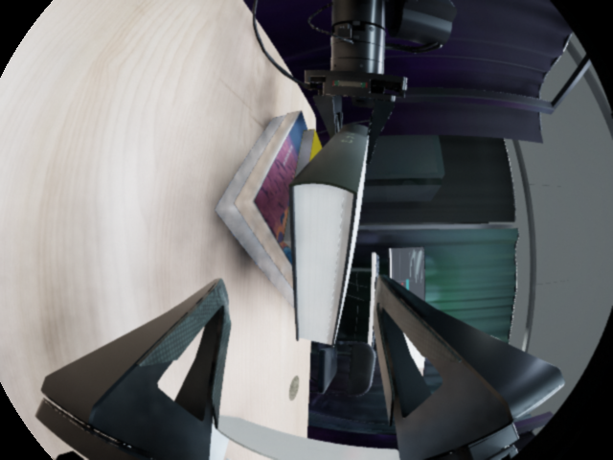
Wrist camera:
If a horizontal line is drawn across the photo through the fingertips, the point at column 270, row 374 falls below it.
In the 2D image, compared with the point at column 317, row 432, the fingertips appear higher.
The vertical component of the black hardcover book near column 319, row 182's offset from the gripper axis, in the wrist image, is 3.7 centimetres up.
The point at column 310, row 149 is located 19.0 centimetres from the end effector's fingertips.
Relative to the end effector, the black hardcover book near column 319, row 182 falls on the right.
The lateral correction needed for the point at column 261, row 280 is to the left.
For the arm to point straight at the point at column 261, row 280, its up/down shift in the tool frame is 11.1 centimetres down.
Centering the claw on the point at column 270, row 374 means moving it 4.3 centimetres left and 23.1 centimetres down.
